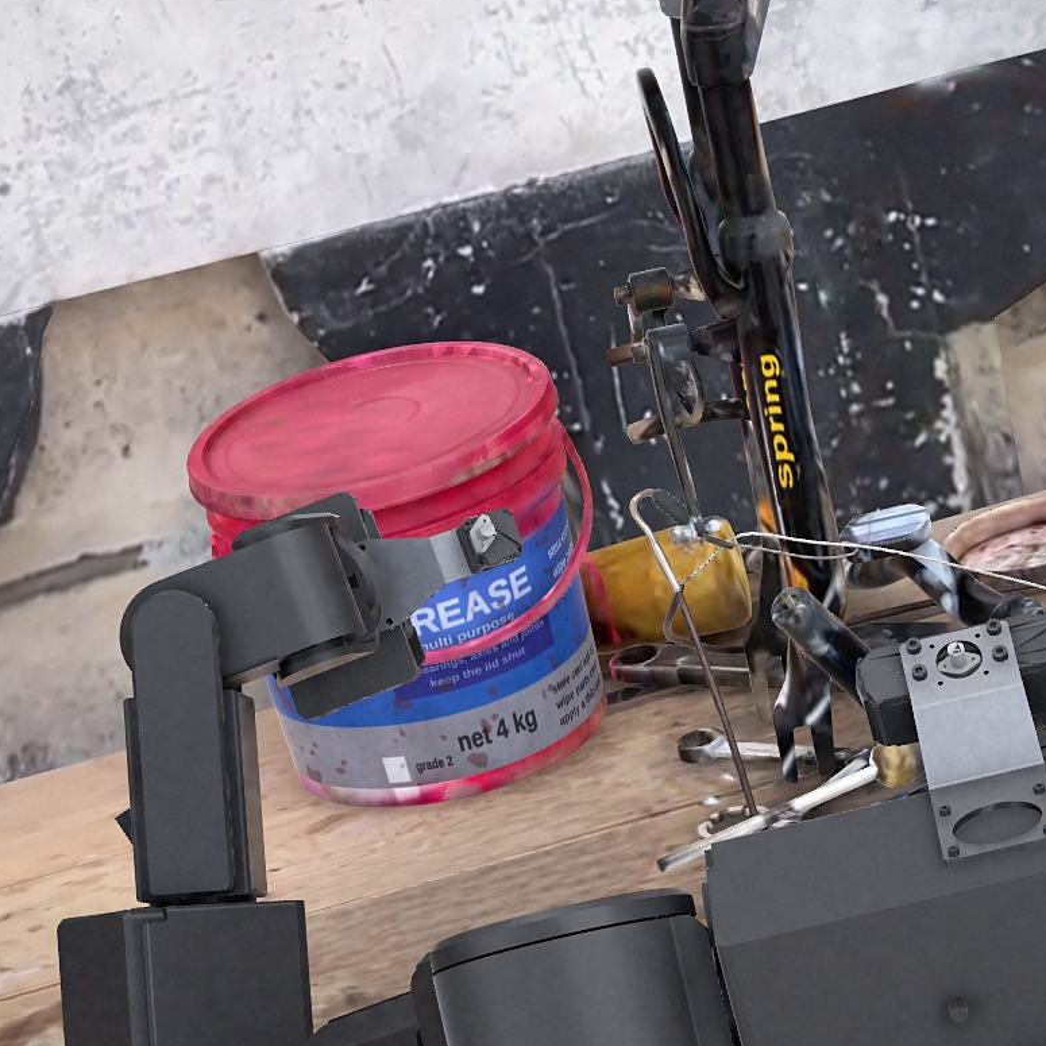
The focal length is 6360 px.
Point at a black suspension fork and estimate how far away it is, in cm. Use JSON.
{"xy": [787, 460], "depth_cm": 332.7}
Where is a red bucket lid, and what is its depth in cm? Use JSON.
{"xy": [383, 444], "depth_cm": 347.8}
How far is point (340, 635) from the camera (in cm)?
311.5
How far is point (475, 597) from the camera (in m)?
3.472
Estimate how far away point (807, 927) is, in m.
2.730
